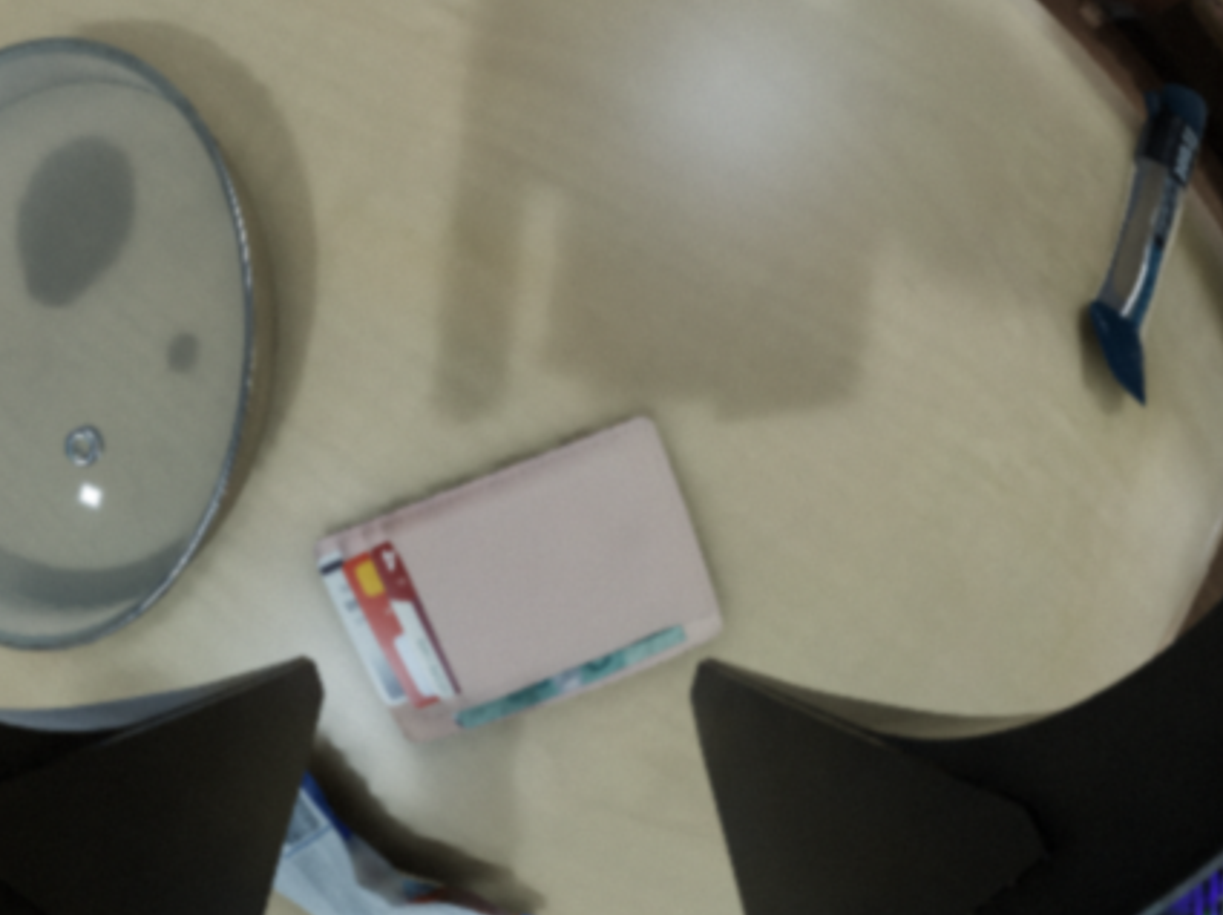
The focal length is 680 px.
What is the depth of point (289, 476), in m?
0.207
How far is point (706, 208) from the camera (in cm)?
20.1
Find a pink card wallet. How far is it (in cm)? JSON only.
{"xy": [571, 594], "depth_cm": 19.8}
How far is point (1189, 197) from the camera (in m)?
0.200
